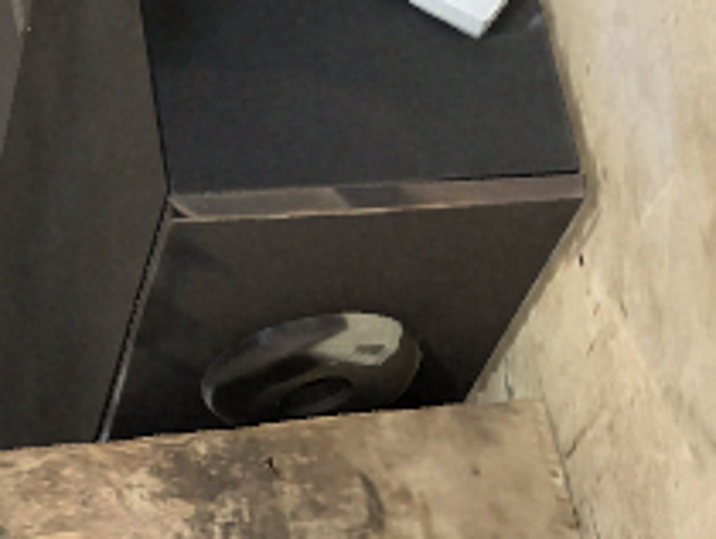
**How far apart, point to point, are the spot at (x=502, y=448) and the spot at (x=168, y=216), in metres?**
Around 0.31 m.

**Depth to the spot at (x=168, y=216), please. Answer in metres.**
Around 1.39 m.

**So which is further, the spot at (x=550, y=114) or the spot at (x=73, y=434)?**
The spot at (x=73, y=434).

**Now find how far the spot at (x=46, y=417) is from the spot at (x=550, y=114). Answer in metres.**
Around 0.59 m.

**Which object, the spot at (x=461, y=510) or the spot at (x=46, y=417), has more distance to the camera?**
The spot at (x=46, y=417).

